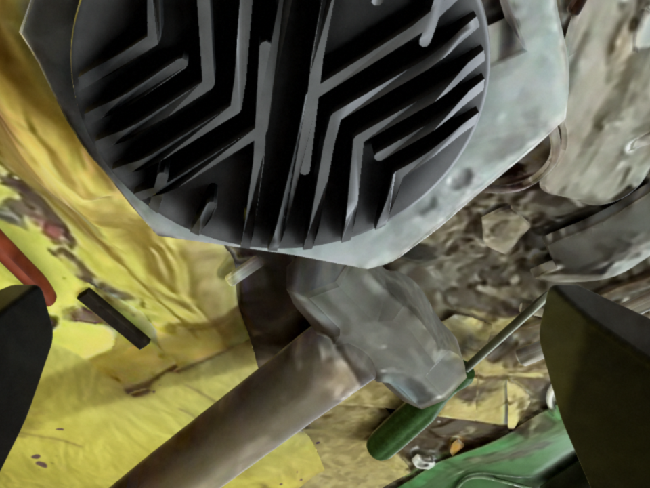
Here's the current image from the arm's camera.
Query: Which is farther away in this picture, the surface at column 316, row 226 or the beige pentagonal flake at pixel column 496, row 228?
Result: beige pentagonal flake at pixel column 496, row 228
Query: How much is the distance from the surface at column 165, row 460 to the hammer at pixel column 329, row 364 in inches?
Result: 3.7
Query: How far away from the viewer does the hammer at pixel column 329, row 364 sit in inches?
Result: 13.7
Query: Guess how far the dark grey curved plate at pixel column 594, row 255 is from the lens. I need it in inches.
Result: 13.5
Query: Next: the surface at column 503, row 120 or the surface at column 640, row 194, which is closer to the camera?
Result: surface at column 503, row 120
